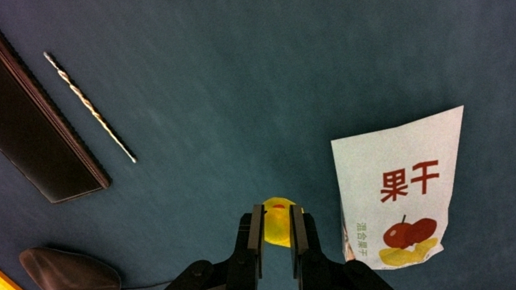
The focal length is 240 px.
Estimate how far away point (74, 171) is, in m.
0.24
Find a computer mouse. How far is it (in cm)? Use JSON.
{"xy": [75, 271], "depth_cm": 28.1}
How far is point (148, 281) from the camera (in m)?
0.33
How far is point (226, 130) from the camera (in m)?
0.23
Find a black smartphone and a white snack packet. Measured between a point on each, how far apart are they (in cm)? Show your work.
Black smartphone: pixel (39, 148), depth: about 22.7 cm
White snack packet: pixel (422, 154), depth: about 20.8 cm
Offset across the image: about 34.7 cm
Depth offset = 22.7 - 20.8 = 1.9 cm
Total distance = sqrt(offset across the image^2 + depth offset^2) = sqrt(34.7^2 + 1.9^2) = 34.8 cm
